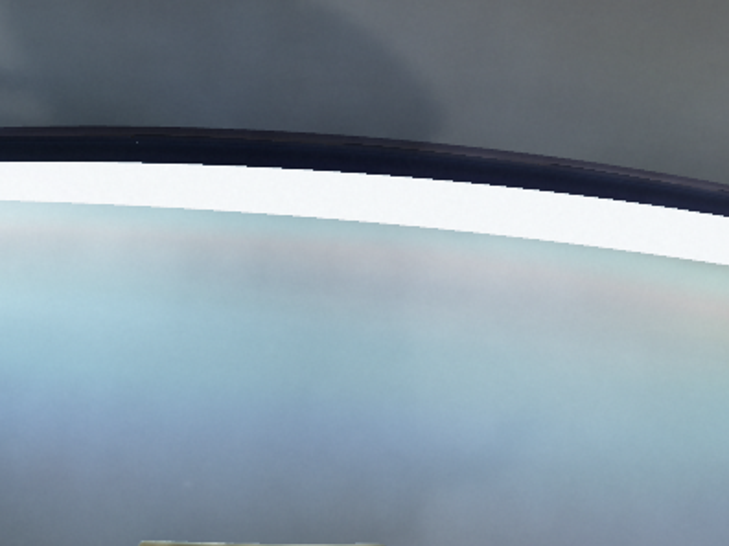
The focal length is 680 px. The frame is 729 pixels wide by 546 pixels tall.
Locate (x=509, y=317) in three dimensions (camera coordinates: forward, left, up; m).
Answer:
(0.286, -0.062, -0.018)

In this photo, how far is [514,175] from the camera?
259 mm

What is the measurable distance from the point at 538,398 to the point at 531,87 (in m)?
0.13

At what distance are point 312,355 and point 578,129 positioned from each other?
136 mm

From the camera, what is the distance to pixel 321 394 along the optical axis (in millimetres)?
262

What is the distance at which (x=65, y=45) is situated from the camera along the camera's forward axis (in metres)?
0.20

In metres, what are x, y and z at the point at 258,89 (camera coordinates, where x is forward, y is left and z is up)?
(0.227, 0.036, 0.064)

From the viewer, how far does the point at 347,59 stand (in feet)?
0.70

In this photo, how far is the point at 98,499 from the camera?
23.4cm

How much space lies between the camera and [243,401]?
25.8 centimetres

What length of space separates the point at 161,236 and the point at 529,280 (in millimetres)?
164

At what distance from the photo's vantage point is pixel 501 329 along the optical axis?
283 mm

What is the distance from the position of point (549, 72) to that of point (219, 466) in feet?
0.61

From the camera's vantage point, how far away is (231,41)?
0.676 ft

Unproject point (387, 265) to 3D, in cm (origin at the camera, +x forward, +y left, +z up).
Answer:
(29.1, -1.0, 0.3)

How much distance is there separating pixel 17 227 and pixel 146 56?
0.409 feet

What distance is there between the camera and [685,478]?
10.24 inches
